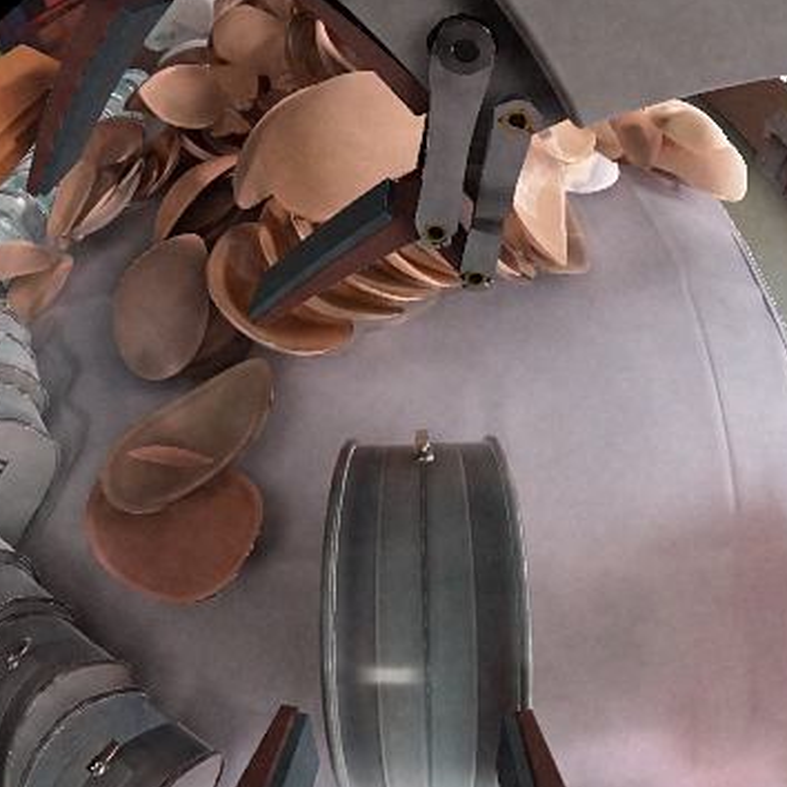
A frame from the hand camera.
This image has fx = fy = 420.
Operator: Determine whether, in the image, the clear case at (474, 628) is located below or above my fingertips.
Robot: Above.
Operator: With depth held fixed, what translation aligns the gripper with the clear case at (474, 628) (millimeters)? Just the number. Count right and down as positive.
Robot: [19, -15]
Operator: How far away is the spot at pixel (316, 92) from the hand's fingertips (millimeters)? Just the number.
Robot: 330
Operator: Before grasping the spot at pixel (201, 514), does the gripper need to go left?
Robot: Yes.
